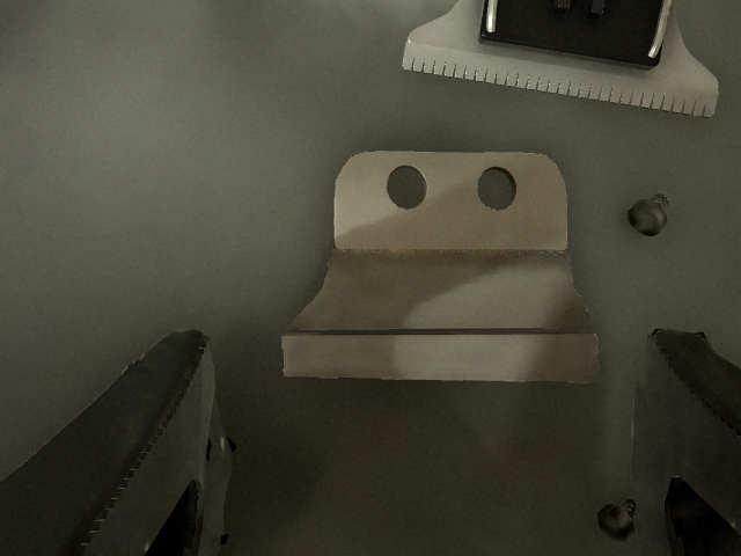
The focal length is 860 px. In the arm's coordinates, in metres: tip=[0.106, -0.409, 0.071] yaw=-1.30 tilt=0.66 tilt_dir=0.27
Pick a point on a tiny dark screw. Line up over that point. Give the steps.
Tiny dark screw: pixel (650, 225)
Where the gripper would land: (419, 366)
Gap right in the image ~ 0.026 m
Gap up in the image ~ 0.016 m
Image right, in the arm's axes = (cos(yaw), sin(yaw)) = (cos(-1.30), sin(-1.30)) = (0.267, -0.964)
Image up, in the arm's axes = (-sin(yaw), cos(yaw)) = (0.964, 0.267)
Move = gap right * image right + gap up * image up = 0.026 * (0.267, -0.964) + 0.016 * (0.964, 0.267) = (0.022, -0.021) m
New position = tip + move = (0.106, -0.409) + (0.022, -0.021) = (0.128, -0.430) m
Distance to move = sqrt(0.022**2 + (-0.021)**2) = 0.030 m
Lined up before moving (within 0.02 m)? 0.030 >= 0.02, so no
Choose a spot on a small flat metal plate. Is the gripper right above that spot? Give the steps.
Small flat metal plate: pixel (522, 266)
Where the gripper would land: (419, 366)
Gap right in the image ~ 0.011 m
Gap up in the image ~ 0.011 m
Image right, in the arm's axes = (cos(yaw), sin(yaw)) = (cos(-1.30), sin(-1.30)) = (0.267, -0.964)
Image up, in the arm's axes = (-sin(yaw), cos(yaw)) = (0.964, 0.267)
Move = gap right * image right + gap up * image up = 0.011 * (0.267, -0.964) + 0.011 * (0.964, 0.267) = (0.014, -0.008) m
New position = tip + move = (0.106, -0.409) + (0.014, -0.008) = (0.120, -0.417) m
Distance to move = sqrt(0.014**2 + (-0.008)**2) = 0.016 m
Lined up (within 0.02 m)? 0.016 < 0.02, so yes
